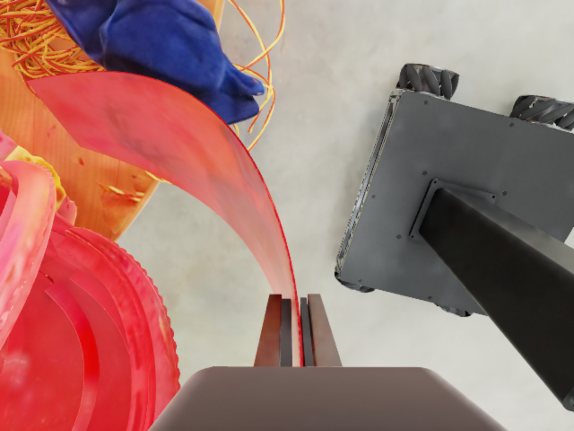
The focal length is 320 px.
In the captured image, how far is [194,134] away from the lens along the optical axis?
17.2 cm

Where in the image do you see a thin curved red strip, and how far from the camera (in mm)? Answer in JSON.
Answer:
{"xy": [93, 118], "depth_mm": 215}

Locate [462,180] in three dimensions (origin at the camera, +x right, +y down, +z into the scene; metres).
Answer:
(0.458, -0.093, 0.833)

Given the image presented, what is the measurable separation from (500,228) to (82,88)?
2.093 feet

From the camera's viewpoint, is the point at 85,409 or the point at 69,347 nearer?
the point at 85,409

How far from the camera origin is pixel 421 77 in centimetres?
89.8

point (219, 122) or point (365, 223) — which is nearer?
point (219, 122)

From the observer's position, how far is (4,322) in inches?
4.73

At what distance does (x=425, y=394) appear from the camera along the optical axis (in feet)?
0.074

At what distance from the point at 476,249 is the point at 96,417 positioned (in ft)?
2.209

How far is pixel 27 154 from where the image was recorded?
29.5 cm

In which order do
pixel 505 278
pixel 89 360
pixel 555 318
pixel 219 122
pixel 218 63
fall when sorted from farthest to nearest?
pixel 505 278, pixel 89 360, pixel 555 318, pixel 218 63, pixel 219 122

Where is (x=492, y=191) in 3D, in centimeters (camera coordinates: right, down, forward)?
(54.1, -6.2, 83.9)

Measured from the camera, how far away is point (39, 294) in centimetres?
44.1

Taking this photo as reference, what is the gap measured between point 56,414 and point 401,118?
34.17 inches

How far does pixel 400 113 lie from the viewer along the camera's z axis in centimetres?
78.7

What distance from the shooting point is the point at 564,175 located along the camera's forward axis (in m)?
0.814

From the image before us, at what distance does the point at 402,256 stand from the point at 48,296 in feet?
2.673
